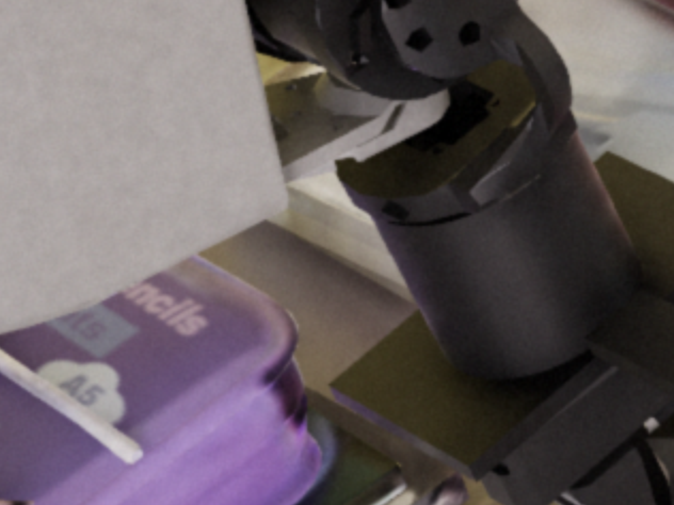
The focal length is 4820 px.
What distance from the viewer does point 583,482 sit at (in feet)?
4.069

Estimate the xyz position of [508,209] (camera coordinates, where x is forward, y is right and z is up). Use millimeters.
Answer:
(1206, 43, 11)

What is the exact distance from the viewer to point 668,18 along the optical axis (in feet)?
4.989

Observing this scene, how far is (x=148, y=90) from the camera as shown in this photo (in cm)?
113.5

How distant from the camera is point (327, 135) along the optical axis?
1187 mm

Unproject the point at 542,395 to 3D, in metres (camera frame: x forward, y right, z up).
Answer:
(1.227, 0.052, -0.036)

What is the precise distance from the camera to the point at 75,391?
4.474 feet

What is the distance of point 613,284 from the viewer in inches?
48.56

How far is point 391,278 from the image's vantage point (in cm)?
149.2

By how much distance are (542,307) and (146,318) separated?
190 mm

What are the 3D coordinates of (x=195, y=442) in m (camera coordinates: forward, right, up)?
(1.346, -0.040, -0.053)

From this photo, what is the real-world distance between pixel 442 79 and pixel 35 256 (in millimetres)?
117

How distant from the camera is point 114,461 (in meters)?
1.342

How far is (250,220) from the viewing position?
1.165 metres
